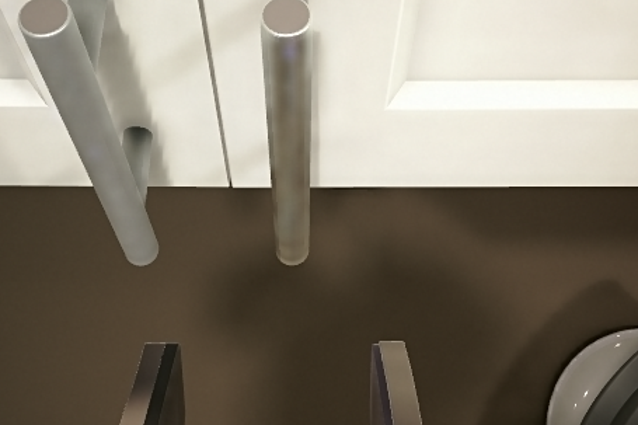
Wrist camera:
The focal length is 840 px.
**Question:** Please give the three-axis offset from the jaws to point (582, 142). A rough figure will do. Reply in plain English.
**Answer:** Should be 0.10 m to the right, 0.01 m up and 0.12 m forward.

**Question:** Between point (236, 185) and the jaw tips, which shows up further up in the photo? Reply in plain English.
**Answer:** In the photo, point (236, 185) appears further up.

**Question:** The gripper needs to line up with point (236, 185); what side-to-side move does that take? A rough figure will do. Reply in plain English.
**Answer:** 0.02 m to the left to line up with point (236, 185).

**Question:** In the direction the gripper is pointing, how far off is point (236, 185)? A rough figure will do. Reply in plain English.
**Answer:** Close to 0.14 m.

